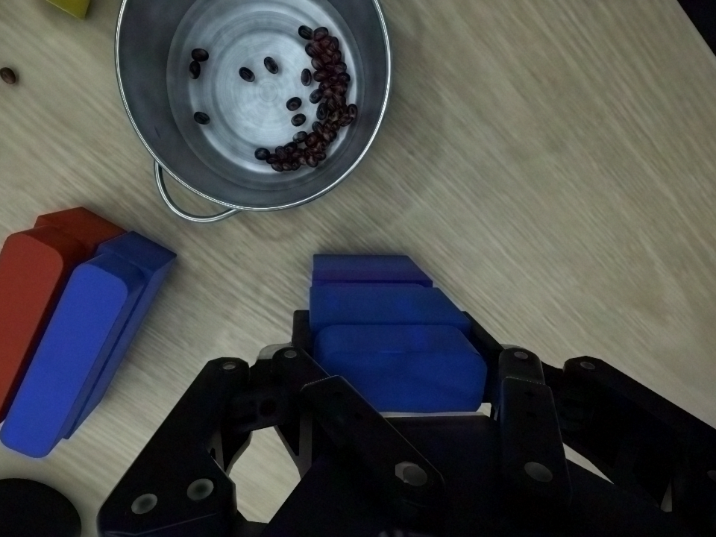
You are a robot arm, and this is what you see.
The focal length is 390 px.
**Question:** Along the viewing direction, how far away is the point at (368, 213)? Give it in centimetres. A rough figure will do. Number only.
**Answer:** 25

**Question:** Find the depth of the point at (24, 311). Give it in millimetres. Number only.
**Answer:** 178

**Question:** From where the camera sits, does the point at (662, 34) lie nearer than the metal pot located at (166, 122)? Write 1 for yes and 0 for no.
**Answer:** 0

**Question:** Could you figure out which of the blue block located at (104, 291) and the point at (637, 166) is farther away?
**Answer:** point at (637, 166)

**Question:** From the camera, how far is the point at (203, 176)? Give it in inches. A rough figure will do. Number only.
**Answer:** 8

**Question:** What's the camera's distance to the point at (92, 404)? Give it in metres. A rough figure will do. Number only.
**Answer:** 0.24

